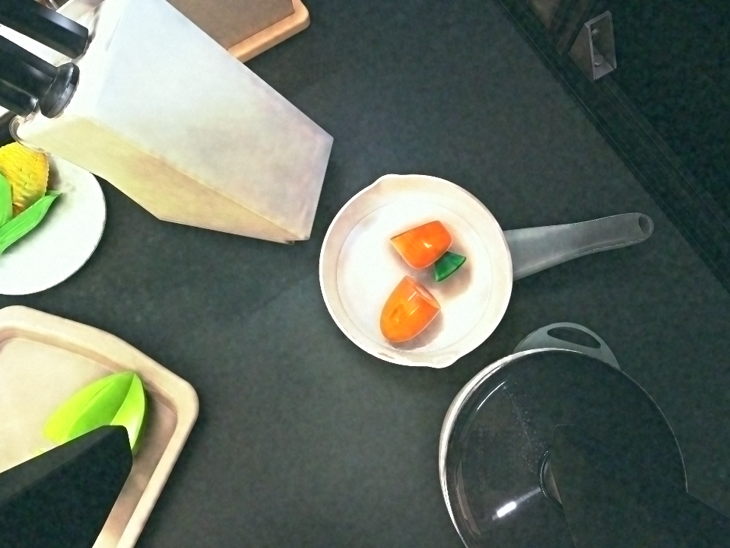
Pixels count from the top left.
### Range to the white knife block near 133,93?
The white knife block near 133,93 sits 19.6 cm from the camera.

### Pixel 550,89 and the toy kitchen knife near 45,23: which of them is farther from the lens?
Of pixel 550,89 and the toy kitchen knife near 45,23, the one sitting further away is pixel 550,89.

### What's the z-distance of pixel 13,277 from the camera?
The camera depth at pixel 13,277 is 30.6 cm.

